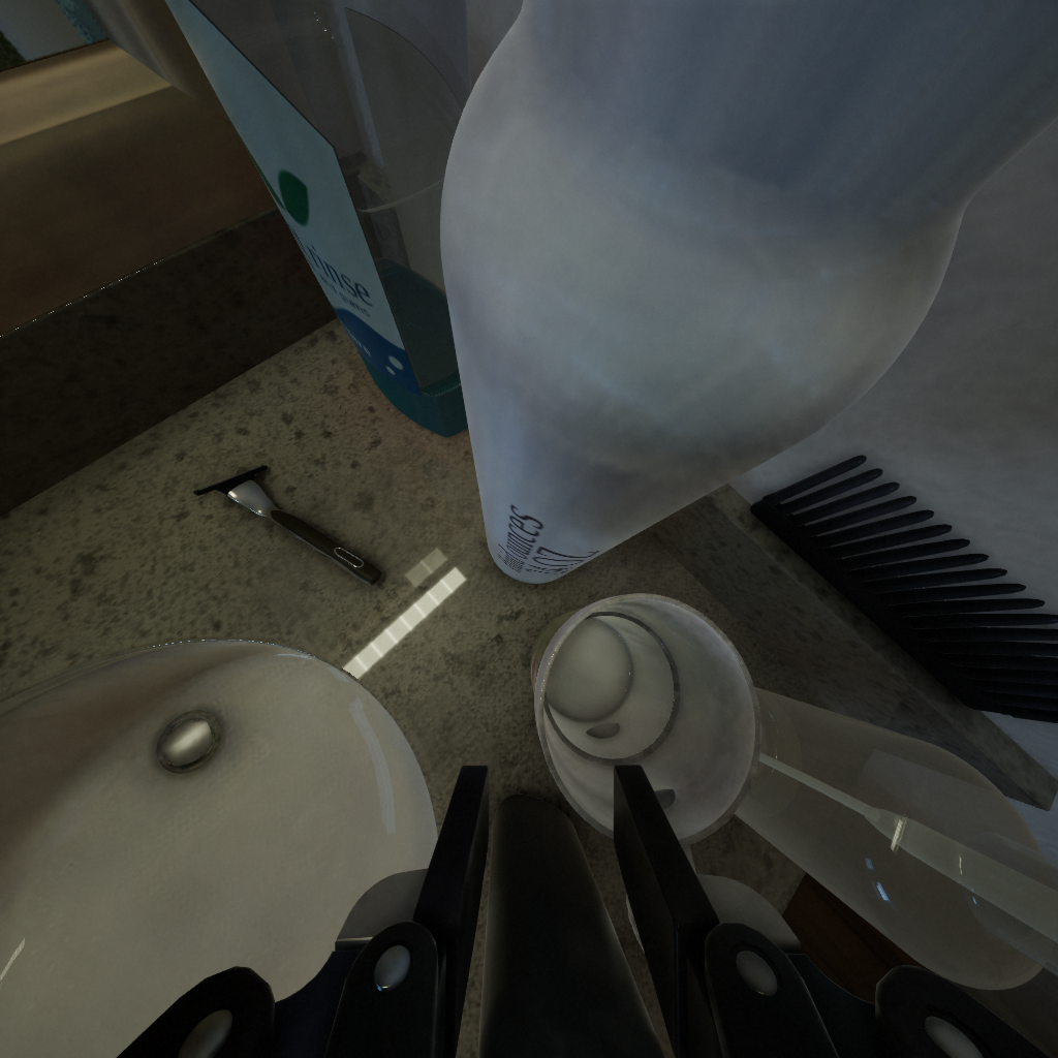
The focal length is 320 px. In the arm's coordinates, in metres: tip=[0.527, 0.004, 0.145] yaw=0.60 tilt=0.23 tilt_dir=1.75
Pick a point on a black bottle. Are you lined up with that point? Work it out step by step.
Black bottle: at (540, 948)
Where the gripper would land: (518, 684)
Error right in the picture ≈ 0.001 m
Error up in the picture ≈ -0.062 m
Picture right, in the arm's axes = (cos(yaw), sin(yaw)) = (cos(0.60), sin(0.60)) = (0.825, 0.565)
Picture up, in the arm's axes = (-sin(yaw), cos(yaw)) = (-0.565, 0.825)
Move = error right × picture right + error up × picture up = 0.001 × (0.825, 0.565) + (-0.062) × (-0.565, 0.825) = (0.036, -0.051) m
New position = tip + move = (0.527, 0.004) + (0.036, -0.051) = (0.563, -0.047) m
Length of the move = √(0.036² + (-0.051)²) = 0.062 m
Lined up (within 0.02 m)? 0.062 ≥ 0.02, so no
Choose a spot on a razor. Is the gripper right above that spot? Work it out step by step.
Razor: at (297, 527)
Where the gripper would land: (518, 684)
Error right in the picture ≈ -0.156 m
Error up in the picture ≈ 0.108 m
Picture right, in the arm's axes = (cos(yaw), sin(yaw)) = (cos(0.60), sin(0.60)) = (0.825, 0.565)
Picture up, in the arm's axes = (-sin(yaw), cos(yaw)) = (-0.565, 0.825)
Move = error right × picture right + error up × picture up = -0.156 × (0.825, 0.565) + 0.108 × (-0.565, 0.825) = (-0.190, 0.001) m
New position = tip + move = (0.527, 0.004) + (-0.190, 0.001) = (0.337, 0.005) m
Length of the move = √((-0.190)² + 0.001²) = 0.190 m
Lined up (within 0.02 m)? 0.190 ≥ 0.02, so no
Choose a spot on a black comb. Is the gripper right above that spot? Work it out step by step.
Black comb: at (1012, 683)
Where the gripper would land: (518, 684)
Error right in the picture ≈ 0.220 m
Error up in the picture ≈ 0.018 m
Picture right, in the arm's axes = (cos(yaw), sin(yaw)) = (cos(0.60), sin(0.60)) = (0.825, 0.565)
Picture up, in the arm's axes = (-sin(yaw), cos(yaw)) = (-0.565, 0.825)
Move = error right × picture right + error up × picture up = 0.220 × (0.825, 0.565) + 0.018 × (-0.565, 0.825) = (0.171, 0.139) m
New position = tip + move = (0.527, 0.004) + (0.171, 0.139) = (0.698, 0.143) m
Length of the move = √(0.171² + 0.139²) = 0.220 m
Lined up (within 0.02 m)? 0.220 ≥ 0.02, so no
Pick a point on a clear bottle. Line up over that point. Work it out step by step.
Clear bottle: at (878, 836)
Where the gripper would land: (518, 684)
Error right in the picture ≈ 0.119 m
Error up in the picture ≈ -0.027 m
Picture right, in the arm's axes = (cos(yaw), sin(yaw)) = (cos(0.60), sin(0.60)) = (0.825, 0.565)
Picture up, in the arm's axes = (-sin(yaw), cos(yaw)) = (-0.565, 0.825)
Move = error right × picture right + error up × picture up = 0.119 × (0.825, 0.565) + (-0.027) × (-0.565, 0.825) = (0.113, 0.045) m
New position = tip + move = (0.527, 0.004) + (0.113, 0.045) = (0.640, 0.049) m
Length of the move = √(0.113² + 0.045²) = 0.122 m
Already lined up (within 0.02 m)? 0.122 ≥ 0.02, so no
